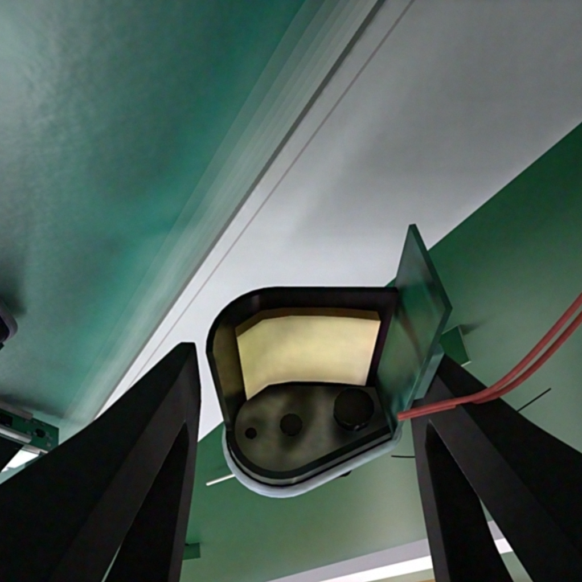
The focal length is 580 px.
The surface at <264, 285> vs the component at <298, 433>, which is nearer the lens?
component at <298, 433>
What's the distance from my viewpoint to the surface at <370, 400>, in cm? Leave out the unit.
11
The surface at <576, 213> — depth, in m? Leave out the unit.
0.16
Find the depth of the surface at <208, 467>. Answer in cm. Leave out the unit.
35
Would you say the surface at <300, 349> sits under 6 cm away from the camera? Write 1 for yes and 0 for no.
0
